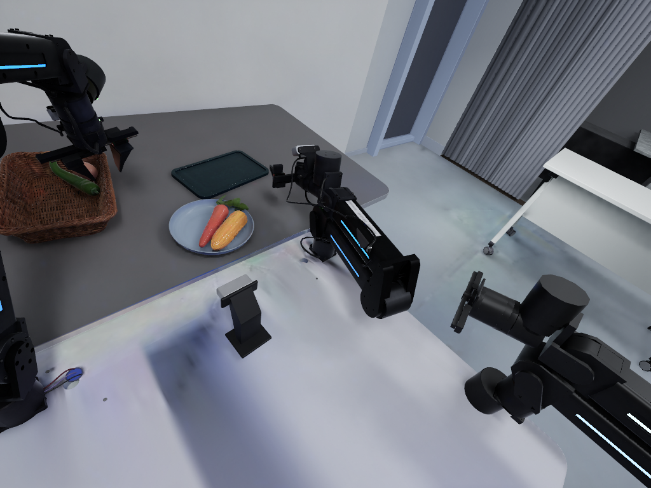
### So which is further, the point at (221, 219) or the point at (109, 270)?
point at (221, 219)

### Need depth of the yellow vegetable at (224, 233) from the camera. Give it in metres. A rough figure will do. Number only.
0.69

### Depth order question: does the point at (330, 114) come after the red produce at (219, 213) going away from the camera? Answer yes or no.
Yes

